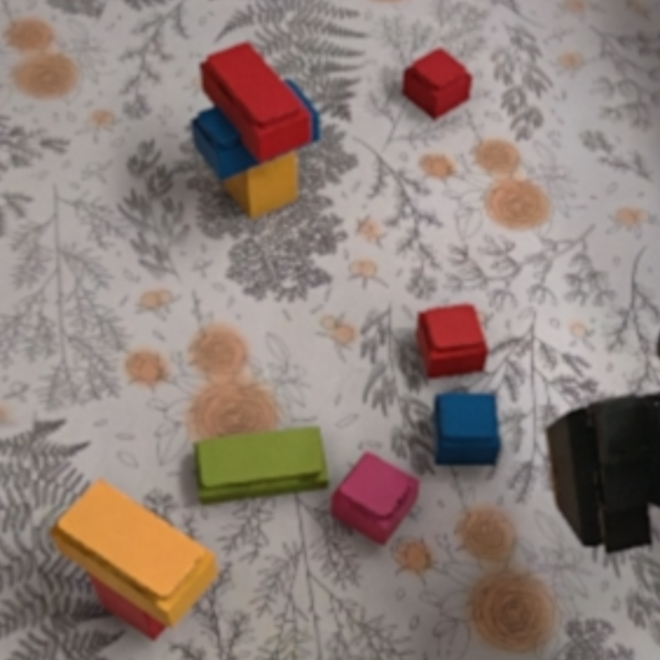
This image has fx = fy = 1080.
Of the small orange toy brick at 263,190 and the long orange toy brick at 94,530, the one with the larger depth is the small orange toy brick.
The segment joining the spot at pixel 471,90 and the spot at pixel 506,422 has a length of 25.4 cm.
Between the spot at pixel 153,628 and the long red toy brick at 232,83, the one more in the foreground is the spot at pixel 153,628.
The camera sees the spot at pixel 534,155 at a depth of 67.9 cm.
From the viewpoint of this photo, the spot at pixel 150,286 is 61.2 cm away.
The spot at pixel 506,422 is at a depth of 55.9 cm.
Seen from the camera, the spot at pixel 436,282 lies at a depth of 61.7 cm.
For the spot at pixel 300,342 versus the spot at pixel 471,90, closer to the camera is the spot at pixel 300,342.
